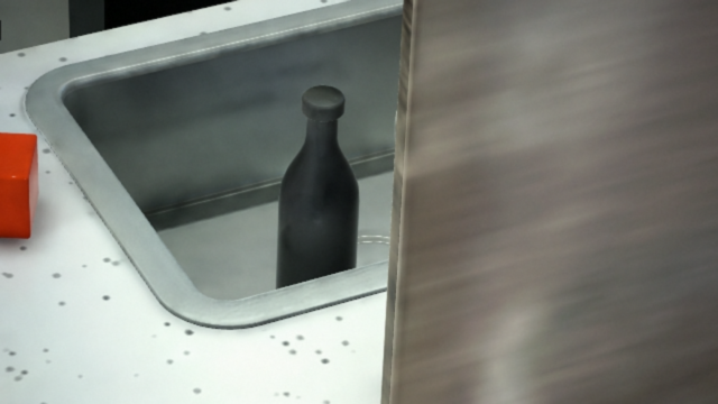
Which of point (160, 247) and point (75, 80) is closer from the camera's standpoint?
point (160, 247)

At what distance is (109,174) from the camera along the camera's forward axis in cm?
109.7

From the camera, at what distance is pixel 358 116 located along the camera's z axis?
4.017 ft

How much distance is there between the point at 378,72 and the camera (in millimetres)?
1218

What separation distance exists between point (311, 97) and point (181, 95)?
11.3cm

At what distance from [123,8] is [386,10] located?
0.265 m

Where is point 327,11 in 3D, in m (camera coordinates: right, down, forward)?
(-0.014, -0.081, 1.201)

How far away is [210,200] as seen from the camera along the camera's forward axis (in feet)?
3.956

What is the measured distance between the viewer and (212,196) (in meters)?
1.207

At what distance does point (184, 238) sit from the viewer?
3.881 ft

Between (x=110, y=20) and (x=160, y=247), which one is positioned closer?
(x=160, y=247)

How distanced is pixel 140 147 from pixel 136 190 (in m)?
0.020

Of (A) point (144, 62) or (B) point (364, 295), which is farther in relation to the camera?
(A) point (144, 62)

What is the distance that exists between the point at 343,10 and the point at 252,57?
4.7 centimetres

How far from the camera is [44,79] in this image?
1.151 metres

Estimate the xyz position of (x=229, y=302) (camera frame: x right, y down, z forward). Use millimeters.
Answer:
(-48, 37, 1035)

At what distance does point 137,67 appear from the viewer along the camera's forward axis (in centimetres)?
116.0

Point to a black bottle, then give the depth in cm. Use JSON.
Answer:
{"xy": [324, 237], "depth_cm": 110.0}
